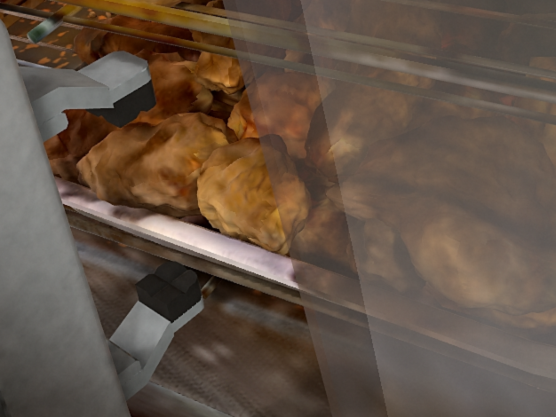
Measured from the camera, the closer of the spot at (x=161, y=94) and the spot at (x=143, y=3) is the spot at (x=143, y=3).
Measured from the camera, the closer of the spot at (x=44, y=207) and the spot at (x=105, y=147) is the spot at (x=44, y=207).
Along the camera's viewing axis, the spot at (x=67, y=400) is 342mm out.
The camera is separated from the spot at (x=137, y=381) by 376mm.
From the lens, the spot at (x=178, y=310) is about 380mm away.
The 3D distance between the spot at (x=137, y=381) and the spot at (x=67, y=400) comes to 39mm.
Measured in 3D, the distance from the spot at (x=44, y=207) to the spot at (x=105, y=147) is 114mm.
